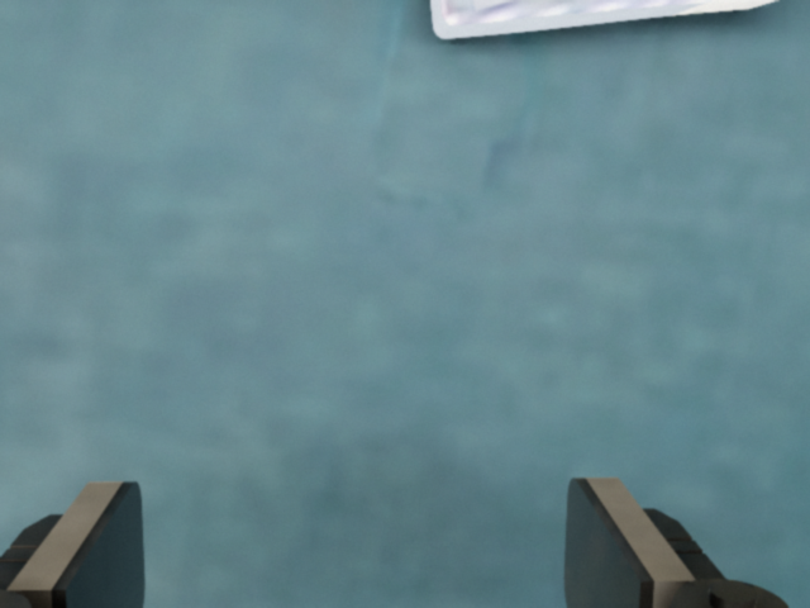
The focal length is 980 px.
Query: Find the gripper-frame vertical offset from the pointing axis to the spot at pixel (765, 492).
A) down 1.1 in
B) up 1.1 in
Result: A
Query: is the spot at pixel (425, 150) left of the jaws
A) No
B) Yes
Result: A
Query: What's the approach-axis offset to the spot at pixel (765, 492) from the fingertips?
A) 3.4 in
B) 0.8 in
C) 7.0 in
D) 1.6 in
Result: A
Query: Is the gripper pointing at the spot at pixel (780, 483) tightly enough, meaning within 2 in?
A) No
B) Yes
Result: A
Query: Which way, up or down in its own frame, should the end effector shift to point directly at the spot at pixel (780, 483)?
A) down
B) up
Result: A
